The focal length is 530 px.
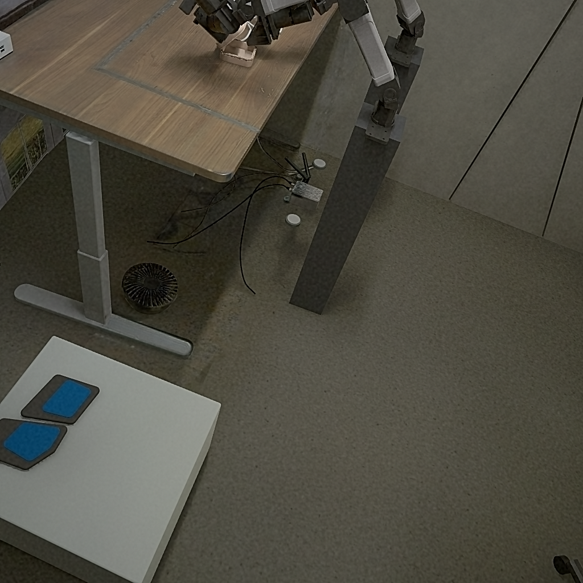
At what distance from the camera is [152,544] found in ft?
4.121

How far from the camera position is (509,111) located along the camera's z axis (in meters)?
2.445

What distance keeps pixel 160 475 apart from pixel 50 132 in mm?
1252

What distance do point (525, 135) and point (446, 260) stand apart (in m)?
0.683

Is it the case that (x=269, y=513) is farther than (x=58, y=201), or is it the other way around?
(x=58, y=201)

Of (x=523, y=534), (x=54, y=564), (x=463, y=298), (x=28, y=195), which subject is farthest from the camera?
(x=463, y=298)

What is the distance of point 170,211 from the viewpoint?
236.7cm

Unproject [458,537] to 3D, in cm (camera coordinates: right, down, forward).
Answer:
(55.0, 81.1, 175.7)

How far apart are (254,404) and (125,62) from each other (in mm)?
1157

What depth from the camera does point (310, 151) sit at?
2.870 metres

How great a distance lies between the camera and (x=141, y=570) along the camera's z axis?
1.218 m

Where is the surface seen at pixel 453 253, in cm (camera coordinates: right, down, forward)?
(79.7, -18.9, 262.5)

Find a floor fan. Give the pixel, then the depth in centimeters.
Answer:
[156, 296], 197.4 centimeters

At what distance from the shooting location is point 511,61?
2.293 m

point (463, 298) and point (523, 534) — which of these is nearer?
point (523, 534)

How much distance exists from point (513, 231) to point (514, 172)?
343 mm

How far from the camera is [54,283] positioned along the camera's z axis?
2005 millimetres

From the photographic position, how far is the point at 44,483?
1.283m

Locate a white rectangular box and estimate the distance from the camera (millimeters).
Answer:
(49,514), 1246 millimeters
